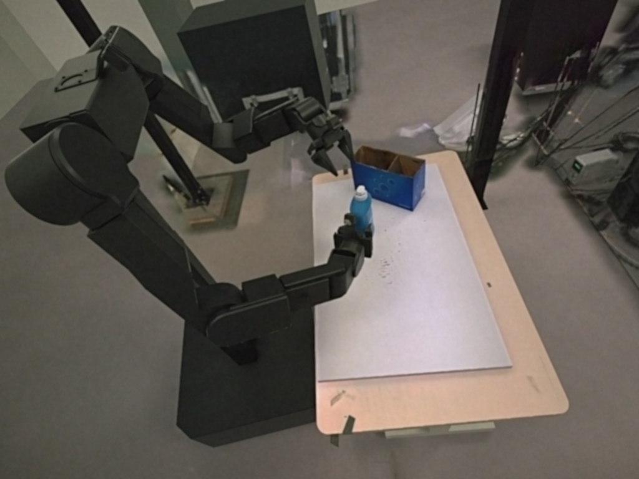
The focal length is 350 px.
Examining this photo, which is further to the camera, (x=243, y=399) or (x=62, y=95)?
(x=243, y=399)

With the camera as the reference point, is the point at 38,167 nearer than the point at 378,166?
Yes

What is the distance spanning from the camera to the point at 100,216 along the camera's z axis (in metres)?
0.527

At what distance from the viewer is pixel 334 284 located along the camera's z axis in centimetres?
78.5

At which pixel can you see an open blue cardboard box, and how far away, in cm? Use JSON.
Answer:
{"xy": [379, 180], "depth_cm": 122.0}

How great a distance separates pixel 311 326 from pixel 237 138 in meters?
0.850

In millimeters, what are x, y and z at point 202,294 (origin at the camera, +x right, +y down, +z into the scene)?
(-237, 112, 704)

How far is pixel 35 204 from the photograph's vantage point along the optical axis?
48.6 centimetres

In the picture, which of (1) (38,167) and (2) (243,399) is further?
(2) (243,399)

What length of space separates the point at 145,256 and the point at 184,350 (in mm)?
1118

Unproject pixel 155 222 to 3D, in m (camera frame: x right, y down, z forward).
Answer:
(-0.274, -0.029, 0.583)

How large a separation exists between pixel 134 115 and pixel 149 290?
34.5 cm

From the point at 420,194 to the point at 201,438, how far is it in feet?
4.050

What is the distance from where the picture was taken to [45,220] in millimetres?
507

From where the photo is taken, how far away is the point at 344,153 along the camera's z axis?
93.5 centimetres

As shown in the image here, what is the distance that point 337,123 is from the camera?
0.814 meters

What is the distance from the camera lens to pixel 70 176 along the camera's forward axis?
0.466m

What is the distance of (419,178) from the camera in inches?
45.94
